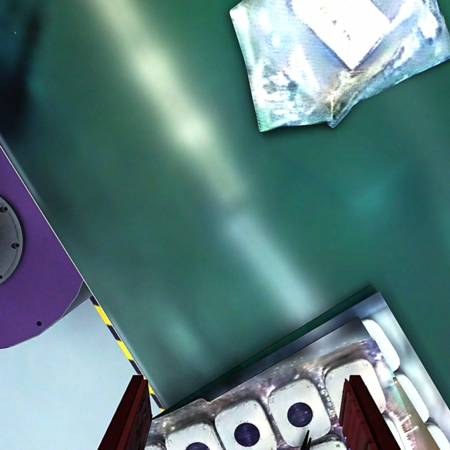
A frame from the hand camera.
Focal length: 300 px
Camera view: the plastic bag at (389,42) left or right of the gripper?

right

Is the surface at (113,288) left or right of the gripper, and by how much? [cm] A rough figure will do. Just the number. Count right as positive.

-10

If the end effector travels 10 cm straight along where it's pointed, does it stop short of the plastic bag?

Yes

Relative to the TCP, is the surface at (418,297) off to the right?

Yes

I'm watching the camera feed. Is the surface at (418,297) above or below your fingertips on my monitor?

Above

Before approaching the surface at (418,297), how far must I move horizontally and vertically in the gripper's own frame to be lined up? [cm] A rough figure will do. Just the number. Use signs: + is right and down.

(14, 3)

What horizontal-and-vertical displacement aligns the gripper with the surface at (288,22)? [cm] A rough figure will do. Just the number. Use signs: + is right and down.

(3, -17)

